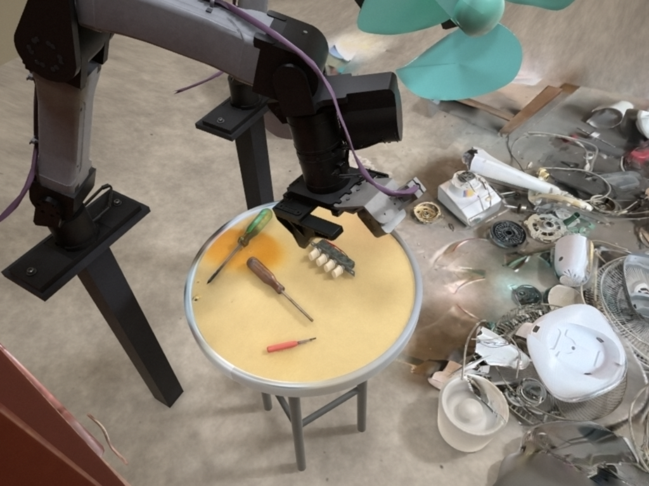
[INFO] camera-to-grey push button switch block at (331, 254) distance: 808 mm
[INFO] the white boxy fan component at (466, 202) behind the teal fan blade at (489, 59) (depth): 760 mm
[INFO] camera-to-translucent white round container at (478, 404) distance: 1129 mm
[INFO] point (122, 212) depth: 830 mm
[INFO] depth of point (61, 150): 625 mm
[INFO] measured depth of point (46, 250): 774 mm
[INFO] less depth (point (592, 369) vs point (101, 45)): point (101, 45)
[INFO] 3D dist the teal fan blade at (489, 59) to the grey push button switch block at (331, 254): 439 mm
